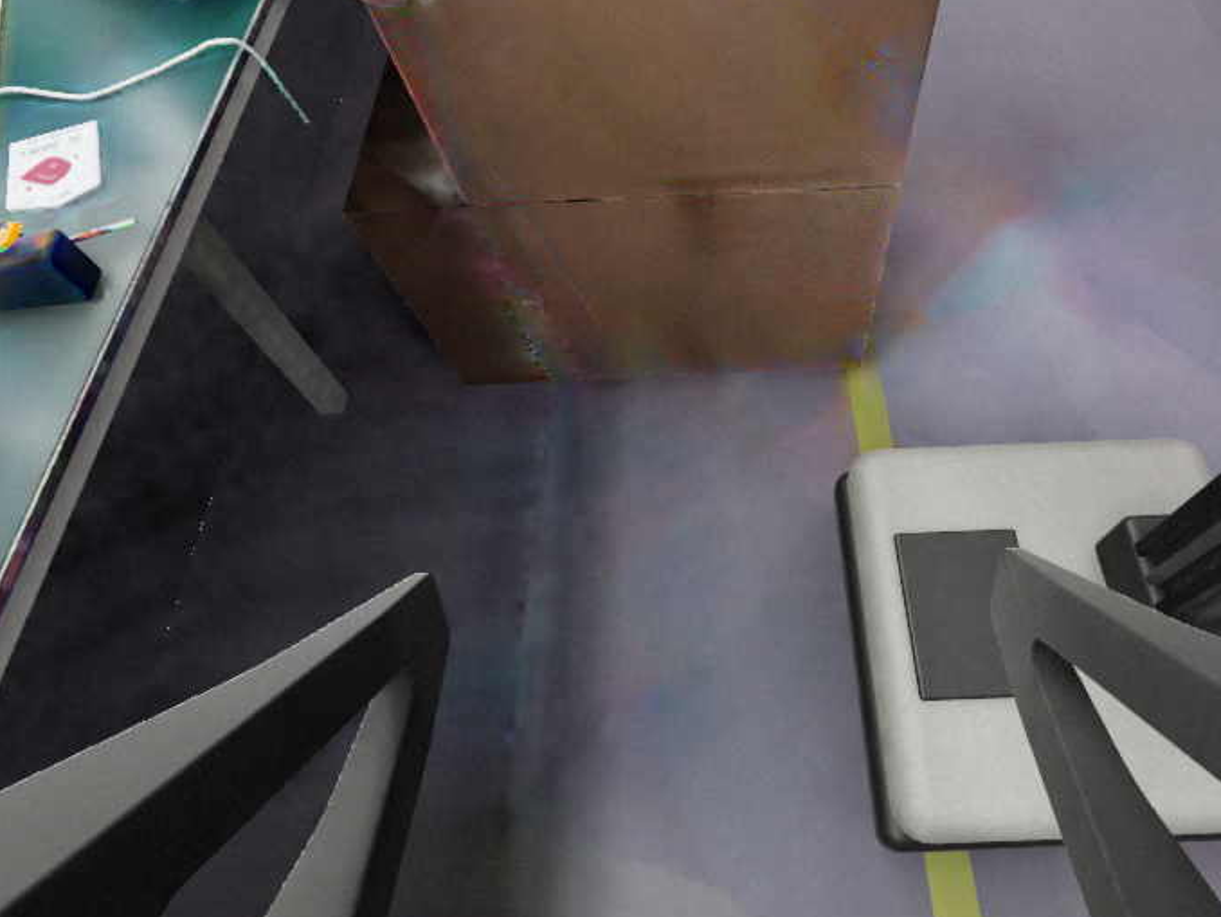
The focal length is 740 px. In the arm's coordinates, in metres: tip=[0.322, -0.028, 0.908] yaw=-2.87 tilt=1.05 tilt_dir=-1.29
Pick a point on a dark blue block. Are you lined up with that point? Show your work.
Dark blue block: at (49, 260)
Where the gripper would land, going straight down: (732, 836)
Error right in the picture: about -0.330 m
Error up in the picture: about 0.242 m
Picture right, in the arm's axes = (cos(yaw), sin(yaw)) = (cos(-2.87), sin(-2.87)) = (-0.963, -0.268)
Picture up, in the arm's axes = (-sin(yaw), cos(yaw)) = (0.268, -0.963)
Move = error right * picture right + error up * picture up = -0.330 * (-0.963, -0.268) + 0.242 * (0.268, -0.963) = (0.383, -0.145) m
New position = tip + move = (0.322, -0.028) + (0.383, -0.145) = (0.705, -0.173) m
Distance to move = sqrt(0.383^2 + (-0.145)^2) = 0.410 m
Lined up (within 0.02 m)? 0.410 >= 0.02, so no
